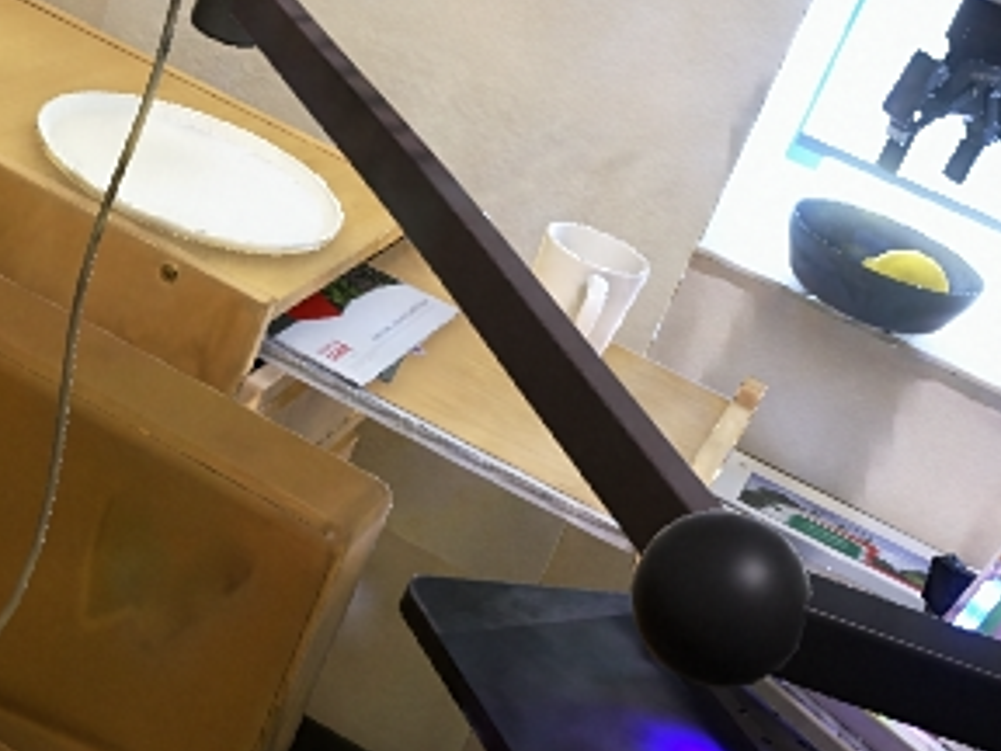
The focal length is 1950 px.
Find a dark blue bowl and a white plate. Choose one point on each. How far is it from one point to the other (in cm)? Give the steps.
Dark blue bowl: at (867, 234), depth: about 184.3 cm
White plate: at (175, 151), depth: about 165.9 cm
Difference across the image: about 65.0 cm
Depth difference = 184.3 - 165.9 = 18.4 cm
Distance = sqrt(difference across the image^2 + depth difference^2) = sqrt(65.0^2 + 18.4^2) = 67.6 cm
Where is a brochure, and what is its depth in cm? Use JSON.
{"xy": [380, 318], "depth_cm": 158.8}
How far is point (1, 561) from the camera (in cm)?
137.1
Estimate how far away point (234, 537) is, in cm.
128.6
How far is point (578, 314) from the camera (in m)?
1.573
